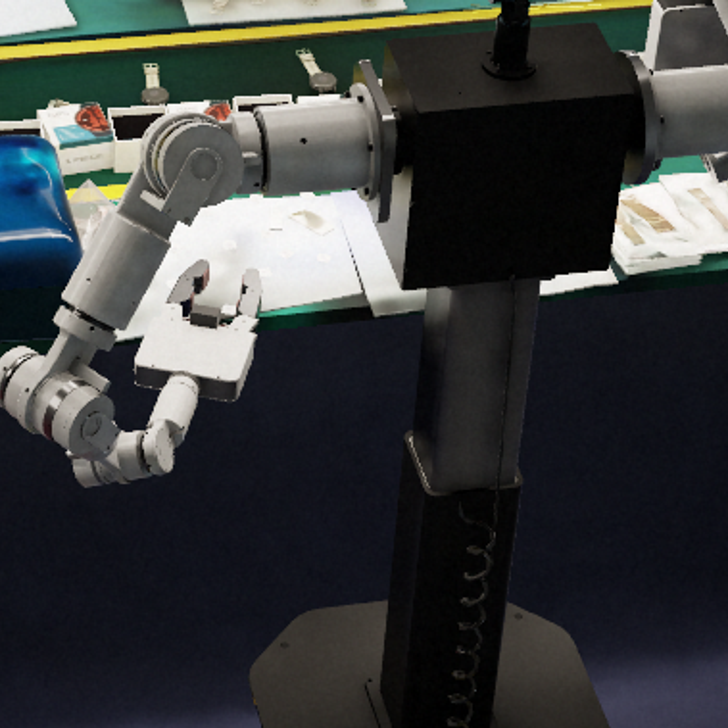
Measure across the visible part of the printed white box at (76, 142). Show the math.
Physical size: about 11.4 cm
Edges: (71, 105), (81, 172)
Size in pixels = sqrt((81 - 71)^2 + (172 - 105)^2) = 68 px
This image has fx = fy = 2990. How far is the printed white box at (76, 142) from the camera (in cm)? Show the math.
Depth = focal length * physical size / size in pixels = 2990 * 11.4 / 68 = 501.3 cm
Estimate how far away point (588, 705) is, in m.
4.574
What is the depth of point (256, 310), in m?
4.401
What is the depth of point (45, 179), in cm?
445.3
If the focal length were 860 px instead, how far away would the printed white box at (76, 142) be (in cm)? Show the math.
Depth = focal length * physical size / size in pixels = 860 * 11.4 / 68 = 144.2 cm
